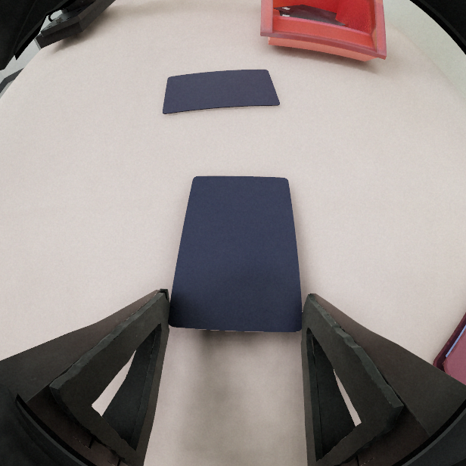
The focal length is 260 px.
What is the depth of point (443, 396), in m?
0.03
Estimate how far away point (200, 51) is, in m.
0.20
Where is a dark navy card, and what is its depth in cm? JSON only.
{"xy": [222, 259], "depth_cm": 11.3}
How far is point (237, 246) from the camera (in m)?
0.12
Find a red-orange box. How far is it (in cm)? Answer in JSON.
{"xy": [360, 25], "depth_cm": 18.1}
